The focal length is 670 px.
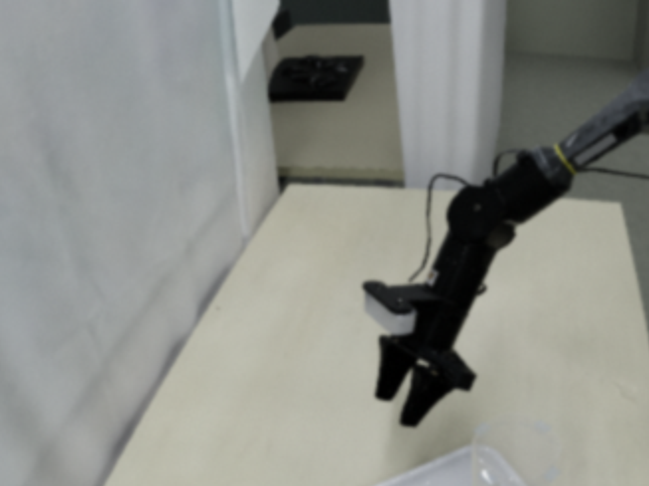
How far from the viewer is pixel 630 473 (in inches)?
27.19

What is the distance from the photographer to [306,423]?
2.724ft

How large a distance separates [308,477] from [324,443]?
0.056 m

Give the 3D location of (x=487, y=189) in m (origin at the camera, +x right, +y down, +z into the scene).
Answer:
(0.162, -0.055, 0.653)

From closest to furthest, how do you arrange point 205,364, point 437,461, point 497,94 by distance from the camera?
1. point 437,461
2. point 205,364
3. point 497,94

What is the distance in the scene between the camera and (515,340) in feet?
3.023

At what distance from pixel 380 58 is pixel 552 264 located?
1.310 m

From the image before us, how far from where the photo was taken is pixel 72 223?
73.4cm

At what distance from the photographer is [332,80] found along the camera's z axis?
186.9 cm

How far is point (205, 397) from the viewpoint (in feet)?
2.922

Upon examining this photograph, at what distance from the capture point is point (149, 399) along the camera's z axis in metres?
0.912

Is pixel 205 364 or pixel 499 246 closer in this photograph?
pixel 499 246

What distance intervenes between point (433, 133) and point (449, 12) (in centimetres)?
25.2

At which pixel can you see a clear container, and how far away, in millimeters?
(515, 461), 610 millimeters

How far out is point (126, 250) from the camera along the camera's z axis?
84.6cm

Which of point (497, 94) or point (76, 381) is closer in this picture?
point (76, 381)

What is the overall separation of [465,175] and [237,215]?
47.7 cm

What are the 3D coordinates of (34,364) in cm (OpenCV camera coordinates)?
(-31.8, 12.3, 67.2)
